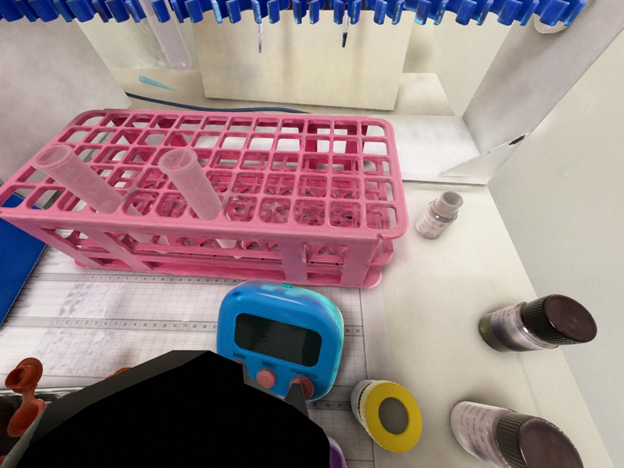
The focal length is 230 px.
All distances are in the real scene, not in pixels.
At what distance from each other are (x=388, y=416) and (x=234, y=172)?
0.485 feet

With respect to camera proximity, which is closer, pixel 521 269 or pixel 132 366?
pixel 132 366

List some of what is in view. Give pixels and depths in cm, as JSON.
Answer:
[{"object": "pink tube rack", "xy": [362, 270], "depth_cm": 14.6}, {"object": "yellow vial cap", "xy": [396, 422], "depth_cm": 9.1}, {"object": "orange microtube", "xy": [19, 378], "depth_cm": 10.5}, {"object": "open vial", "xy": [441, 206], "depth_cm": 16.4}, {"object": "translucent tube", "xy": [68, 163], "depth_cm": 10.5}]

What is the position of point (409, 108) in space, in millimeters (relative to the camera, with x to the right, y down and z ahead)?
(127, -163, 295)

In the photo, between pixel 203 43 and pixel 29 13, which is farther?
pixel 203 43

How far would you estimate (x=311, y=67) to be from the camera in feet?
0.91

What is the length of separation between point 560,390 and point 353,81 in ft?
1.09

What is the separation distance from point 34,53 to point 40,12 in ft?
0.29

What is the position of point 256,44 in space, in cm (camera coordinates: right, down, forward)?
(-6.7, -22.9, 27.3)

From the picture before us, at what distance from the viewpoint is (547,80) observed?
0.16m

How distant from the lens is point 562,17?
0.419ft

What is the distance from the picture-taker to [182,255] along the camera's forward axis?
6.04 inches

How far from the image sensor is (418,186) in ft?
0.74

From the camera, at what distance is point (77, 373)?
145 millimetres

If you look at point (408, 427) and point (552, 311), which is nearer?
point (408, 427)

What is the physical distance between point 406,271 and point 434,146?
142 millimetres

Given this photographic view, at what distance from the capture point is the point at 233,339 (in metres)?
0.13

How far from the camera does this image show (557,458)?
0.276 feet
